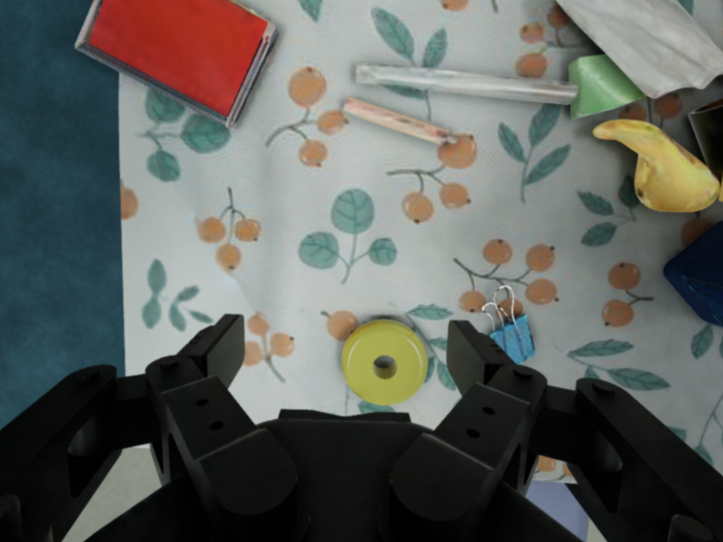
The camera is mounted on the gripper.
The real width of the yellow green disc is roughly 6.4 cm.
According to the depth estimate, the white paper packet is 22.0 cm from the camera.
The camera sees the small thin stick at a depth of 24.0 cm.
